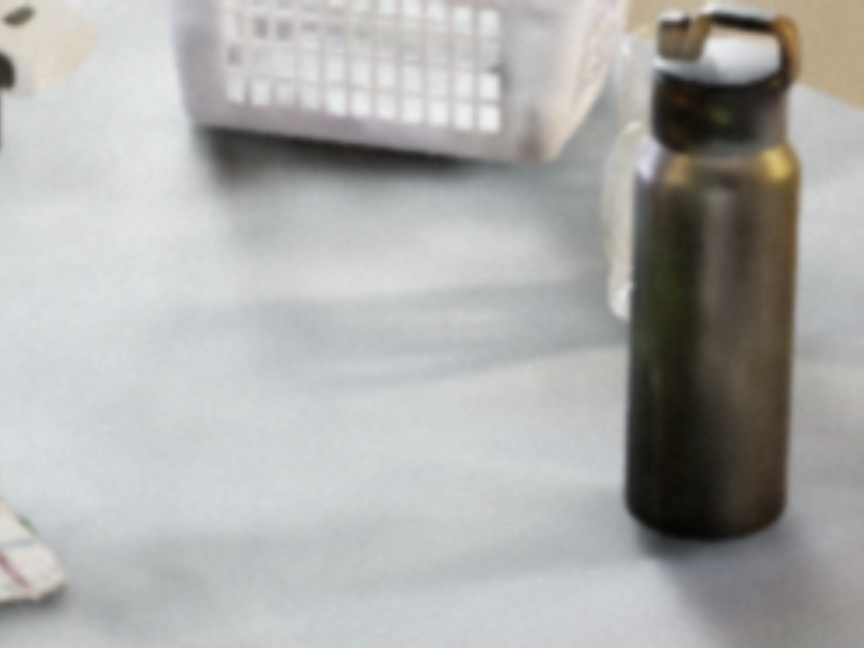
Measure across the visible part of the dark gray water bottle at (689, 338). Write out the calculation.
True span ≈ 8.4 cm
Edge pixels: (630, 336), (793, 343)
Span in pixels = √((793 − 630)² + (343 − 336)²) = 163 px
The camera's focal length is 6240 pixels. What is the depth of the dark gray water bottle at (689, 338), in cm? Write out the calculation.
Distance from the camera = focal length × true span ÷ span in pixels = 6240 × 8.4 ÷ 163 = 321.6 cm
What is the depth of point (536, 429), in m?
3.40
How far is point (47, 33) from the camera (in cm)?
311.1
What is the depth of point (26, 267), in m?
3.60
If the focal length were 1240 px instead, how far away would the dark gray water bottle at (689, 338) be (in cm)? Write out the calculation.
Distance from the camera = focal length × true span ÷ span in pixels = 1240 × 8.4 ÷ 163 = 63.9 cm
